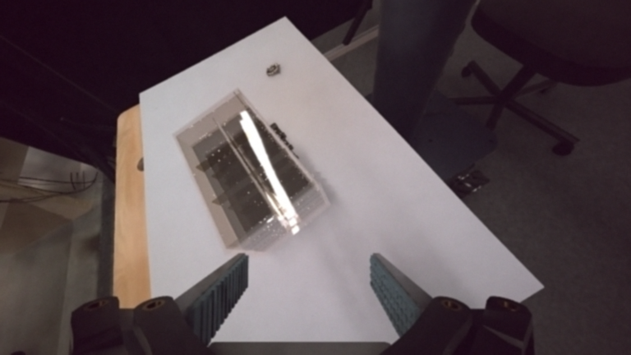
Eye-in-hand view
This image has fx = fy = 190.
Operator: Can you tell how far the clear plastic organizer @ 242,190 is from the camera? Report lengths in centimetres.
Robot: The depth is 23.3 cm.
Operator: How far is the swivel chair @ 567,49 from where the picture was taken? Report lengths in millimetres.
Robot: That's 498 mm.
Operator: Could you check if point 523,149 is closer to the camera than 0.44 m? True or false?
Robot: false
